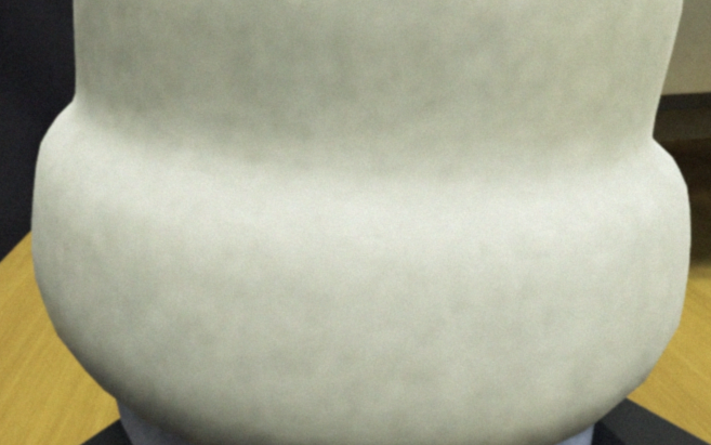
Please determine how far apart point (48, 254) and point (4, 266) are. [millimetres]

362 millimetres

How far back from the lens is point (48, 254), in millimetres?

48 millimetres

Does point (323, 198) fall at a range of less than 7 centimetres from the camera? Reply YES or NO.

YES

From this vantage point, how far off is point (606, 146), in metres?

0.043 metres

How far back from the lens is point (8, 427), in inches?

7.9 inches

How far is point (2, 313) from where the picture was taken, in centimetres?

27.2 centimetres

